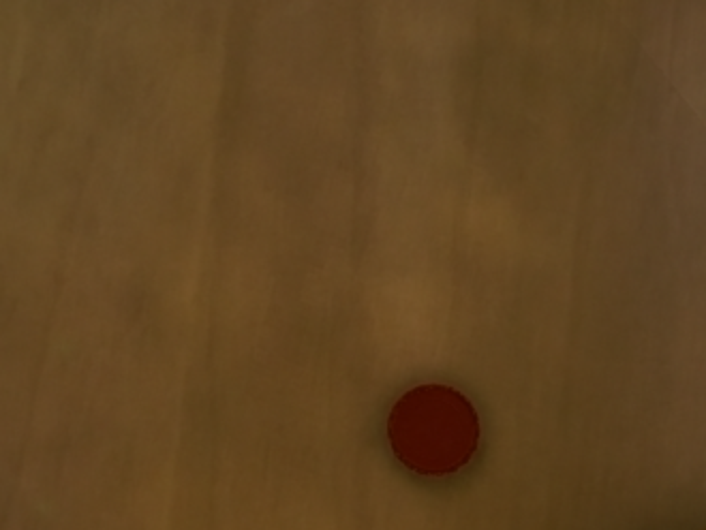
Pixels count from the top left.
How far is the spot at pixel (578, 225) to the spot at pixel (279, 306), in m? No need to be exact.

0.11 meters

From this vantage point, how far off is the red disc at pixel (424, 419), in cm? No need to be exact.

20 centimeters

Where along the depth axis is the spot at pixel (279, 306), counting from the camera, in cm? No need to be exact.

20 centimeters

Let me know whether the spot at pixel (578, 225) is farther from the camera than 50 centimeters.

No

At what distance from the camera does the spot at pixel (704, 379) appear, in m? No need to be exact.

0.21 meters

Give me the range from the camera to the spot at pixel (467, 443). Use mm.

196 millimeters

